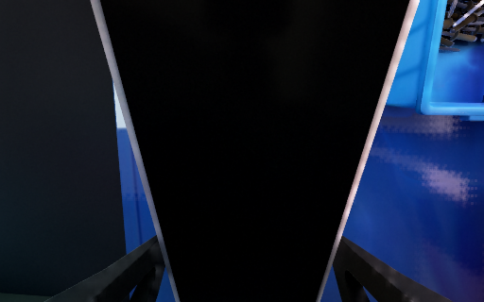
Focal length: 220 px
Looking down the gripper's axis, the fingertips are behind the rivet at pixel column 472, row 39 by 10.8 centimetres.
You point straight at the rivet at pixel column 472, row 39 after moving 16.8 centimetres right and 9.8 centimetres up.
